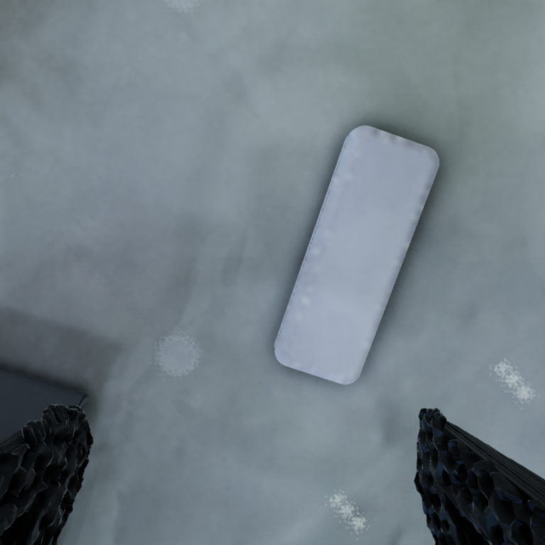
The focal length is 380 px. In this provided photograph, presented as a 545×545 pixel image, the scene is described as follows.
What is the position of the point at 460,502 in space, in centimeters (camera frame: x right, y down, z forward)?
(3.6, 4.4, 7.2)

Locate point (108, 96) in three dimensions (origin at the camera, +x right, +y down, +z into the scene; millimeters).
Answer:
(-89, -95, 205)

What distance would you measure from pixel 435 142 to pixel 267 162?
3.62 inches

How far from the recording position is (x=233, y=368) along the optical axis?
22.3 cm

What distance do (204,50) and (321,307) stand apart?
15.0cm

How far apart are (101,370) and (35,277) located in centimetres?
6.5

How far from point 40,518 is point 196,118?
18.7 cm

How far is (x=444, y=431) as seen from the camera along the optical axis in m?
0.08

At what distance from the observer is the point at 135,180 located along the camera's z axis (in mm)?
210

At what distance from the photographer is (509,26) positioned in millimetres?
200

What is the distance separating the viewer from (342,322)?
0.20m

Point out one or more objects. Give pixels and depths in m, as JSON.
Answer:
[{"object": "white rounded rectangular block", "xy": [358, 221], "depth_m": 0.195}]

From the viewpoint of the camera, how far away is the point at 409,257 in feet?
0.71

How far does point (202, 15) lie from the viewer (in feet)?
0.66

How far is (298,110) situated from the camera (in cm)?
20.6

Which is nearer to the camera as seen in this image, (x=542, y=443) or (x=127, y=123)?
(x=127, y=123)

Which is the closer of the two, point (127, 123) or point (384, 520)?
point (127, 123)

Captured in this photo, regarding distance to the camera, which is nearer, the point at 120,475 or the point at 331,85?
the point at 331,85
